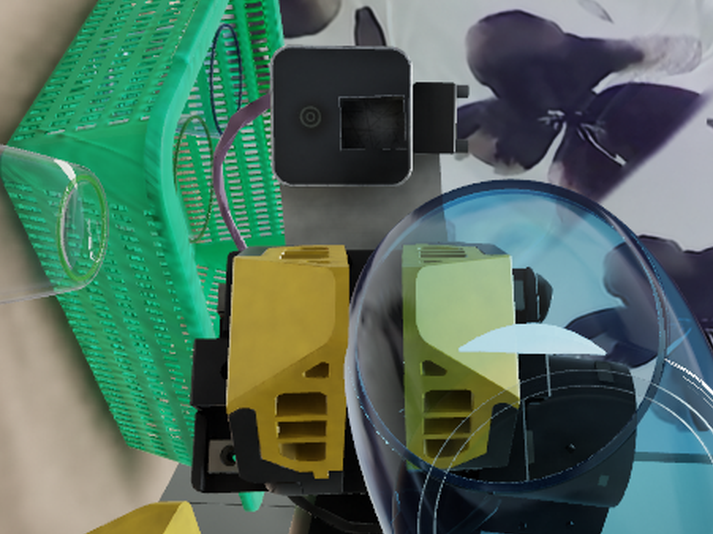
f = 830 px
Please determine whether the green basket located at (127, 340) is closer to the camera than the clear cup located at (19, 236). No.
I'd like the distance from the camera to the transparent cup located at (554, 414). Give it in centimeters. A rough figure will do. Approximately 11cm.
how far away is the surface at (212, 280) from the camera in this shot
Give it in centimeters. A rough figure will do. Approximately 76cm.
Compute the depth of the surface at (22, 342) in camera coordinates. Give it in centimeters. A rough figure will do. Approximately 48cm.
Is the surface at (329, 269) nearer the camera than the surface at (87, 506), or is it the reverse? The surface at (329, 269).
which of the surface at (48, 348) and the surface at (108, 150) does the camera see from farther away The surface at (48, 348).
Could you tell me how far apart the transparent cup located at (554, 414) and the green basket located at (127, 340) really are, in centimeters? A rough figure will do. Approximately 44cm.
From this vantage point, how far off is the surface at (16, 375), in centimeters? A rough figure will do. Approximately 48cm.
